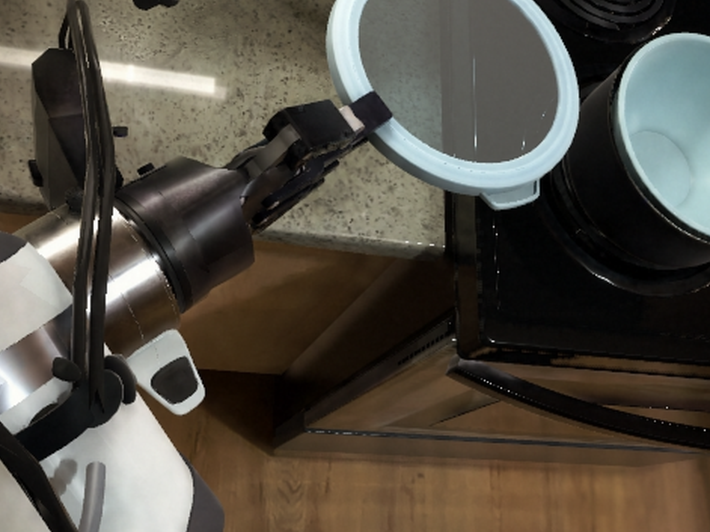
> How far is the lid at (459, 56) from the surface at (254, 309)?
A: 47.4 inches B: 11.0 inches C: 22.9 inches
C
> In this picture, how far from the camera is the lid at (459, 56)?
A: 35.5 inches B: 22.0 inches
B
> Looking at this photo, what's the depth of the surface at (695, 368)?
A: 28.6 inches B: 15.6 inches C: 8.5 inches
A
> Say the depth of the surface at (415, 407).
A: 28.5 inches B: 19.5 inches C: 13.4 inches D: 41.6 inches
D
